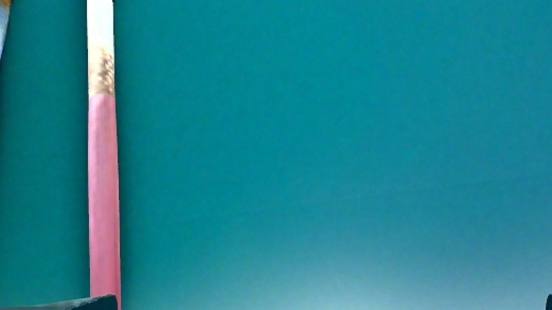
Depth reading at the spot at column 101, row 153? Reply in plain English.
The z-distance from the camera to the spot at column 101, row 153 is 290 mm.
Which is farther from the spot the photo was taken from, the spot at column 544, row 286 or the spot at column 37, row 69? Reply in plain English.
Of the spot at column 544, row 286 and the spot at column 37, row 69, the camera is farther from the spot at column 37, row 69.
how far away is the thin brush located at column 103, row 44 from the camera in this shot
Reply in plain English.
The distance from the camera to the thin brush located at column 103, row 44 is 319 mm.
